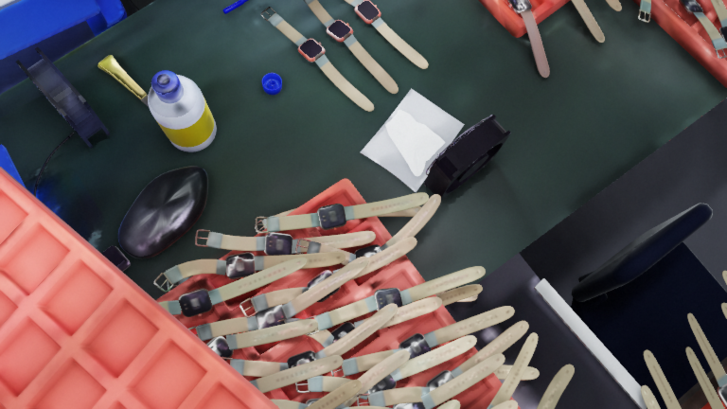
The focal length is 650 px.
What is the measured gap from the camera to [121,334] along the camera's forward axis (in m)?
0.750

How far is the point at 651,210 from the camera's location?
1.899 metres

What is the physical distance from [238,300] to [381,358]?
0.731 feet

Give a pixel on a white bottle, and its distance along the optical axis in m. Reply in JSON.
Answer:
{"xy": [181, 129], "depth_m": 0.961}

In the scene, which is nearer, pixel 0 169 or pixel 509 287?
pixel 0 169

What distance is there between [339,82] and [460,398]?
54.6 cm

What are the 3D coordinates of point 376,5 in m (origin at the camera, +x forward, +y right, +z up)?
(1.150, 0.023, 0.353)

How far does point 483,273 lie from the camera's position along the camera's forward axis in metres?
0.929

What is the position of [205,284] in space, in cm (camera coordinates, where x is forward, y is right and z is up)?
(92.5, -22.5, -11.4)

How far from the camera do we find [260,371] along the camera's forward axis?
878 millimetres

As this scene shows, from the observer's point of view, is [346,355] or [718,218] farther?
[718,218]

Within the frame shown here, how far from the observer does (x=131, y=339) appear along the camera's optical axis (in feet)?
2.453

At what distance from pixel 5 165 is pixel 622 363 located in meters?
1.148

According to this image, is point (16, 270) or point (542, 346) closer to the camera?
point (16, 270)

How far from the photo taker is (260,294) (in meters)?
0.903

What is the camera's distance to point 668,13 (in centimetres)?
117.0

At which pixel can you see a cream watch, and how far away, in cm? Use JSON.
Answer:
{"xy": [369, 15], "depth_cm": 113.9}

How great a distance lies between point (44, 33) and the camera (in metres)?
1.058

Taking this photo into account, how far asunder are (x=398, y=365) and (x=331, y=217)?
0.767 feet
